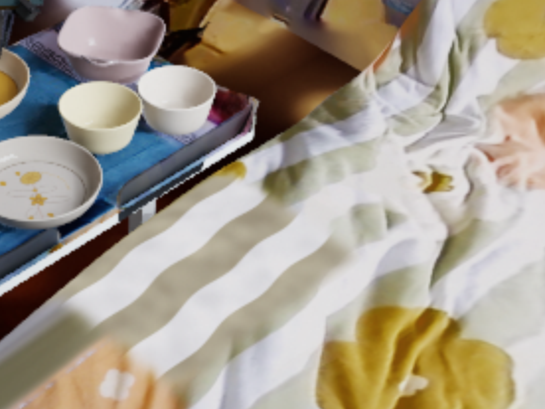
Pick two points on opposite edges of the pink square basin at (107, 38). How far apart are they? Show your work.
Actual size ≈ 15.9 cm
Edge pixels: (57, 37), (155, 51)
Size in the image = √((155 - 57)² + (51 - 37)²) = 99 px
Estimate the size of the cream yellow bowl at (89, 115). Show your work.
Actual size ≈ 11.1 cm
Edge pixels: (61, 117), (140, 117)
Size in the image = 140 - 61 = 79 px
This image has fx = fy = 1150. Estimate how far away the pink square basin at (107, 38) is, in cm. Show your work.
Depth = focal length · actual size / size in the image = 1150 · 15.9 / 99 = 184.7 cm
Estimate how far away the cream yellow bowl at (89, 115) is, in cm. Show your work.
Depth = focal length · actual size / size in the image = 1150 · 11.1 / 79 = 161.6 cm
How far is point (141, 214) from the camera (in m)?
1.848
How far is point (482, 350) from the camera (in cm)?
158.6
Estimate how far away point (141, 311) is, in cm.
163.0
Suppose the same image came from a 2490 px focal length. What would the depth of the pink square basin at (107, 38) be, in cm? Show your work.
Depth = focal length · actual size / size in the image = 2490 · 15.9 / 99 = 399.9 cm
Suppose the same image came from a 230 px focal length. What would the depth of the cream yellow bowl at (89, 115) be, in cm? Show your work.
Depth = focal length · actual size / size in the image = 230 · 11.1 / 79 = 32.3 cm
